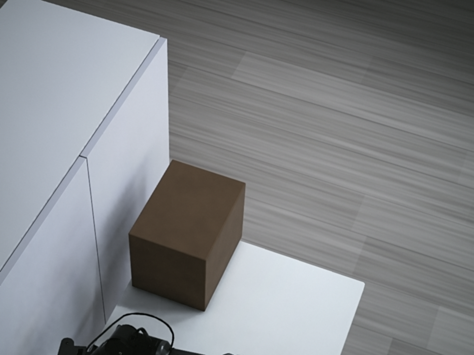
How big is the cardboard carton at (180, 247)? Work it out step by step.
True size ≈ 33.6 cm
Opposite edges: (162, 297), (208, 170)
Size in pixels = √((208 − 162)² + (297 − 170)²) = 135 px
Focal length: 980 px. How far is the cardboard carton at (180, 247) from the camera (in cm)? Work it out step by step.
Distance from the camera = focal length × true size / size in pixels = 980 × 33.6 / 135 = 243.9 cm
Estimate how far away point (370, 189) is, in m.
3.713
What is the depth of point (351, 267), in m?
3.472
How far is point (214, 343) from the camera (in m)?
2.384
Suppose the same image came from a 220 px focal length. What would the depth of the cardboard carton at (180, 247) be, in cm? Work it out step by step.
Distance from the camera = focal length × true size / size in pixels = 220 × 33.6 / 135 = 54.8 cm
